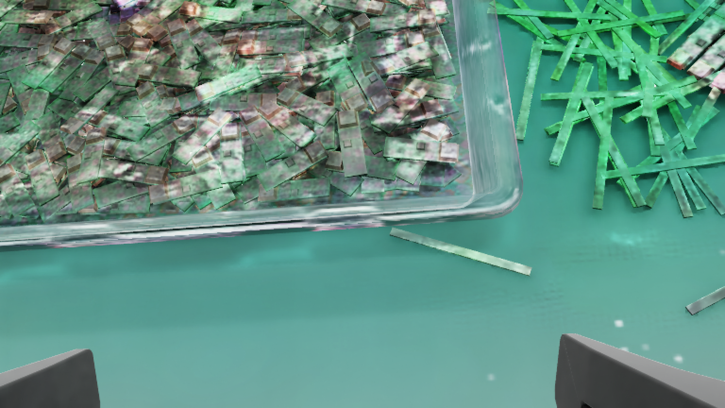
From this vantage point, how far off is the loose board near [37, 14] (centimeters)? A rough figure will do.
38 centimeters.

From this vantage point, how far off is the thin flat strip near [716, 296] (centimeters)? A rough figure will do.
27 centimeters.

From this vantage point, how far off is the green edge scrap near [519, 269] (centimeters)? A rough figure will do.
29 centimeters.

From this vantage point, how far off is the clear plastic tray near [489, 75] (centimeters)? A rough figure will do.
31 centimeters.

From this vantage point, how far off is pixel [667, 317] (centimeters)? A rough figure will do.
27 centimeters.

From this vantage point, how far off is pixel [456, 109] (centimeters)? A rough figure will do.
32 centimeters.

